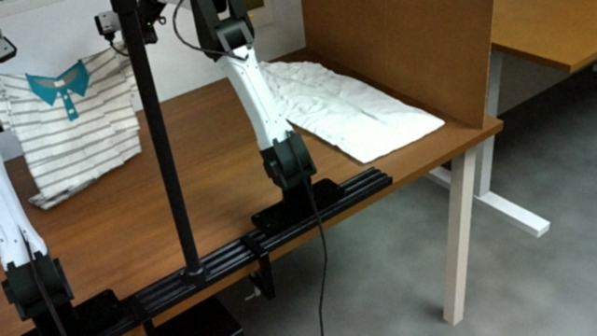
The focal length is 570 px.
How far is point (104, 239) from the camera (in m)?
1.212
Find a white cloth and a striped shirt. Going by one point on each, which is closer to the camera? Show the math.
White cloth: pixel (350, 101), depth ≈ 159.4 cm
Striped shirt: pixel (74, 141), depth ≈ 137.8 cm
Comparison: 137.8 < 159.4
Closer to the camera: striped shirt
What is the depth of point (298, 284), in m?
2.059
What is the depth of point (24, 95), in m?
1.313
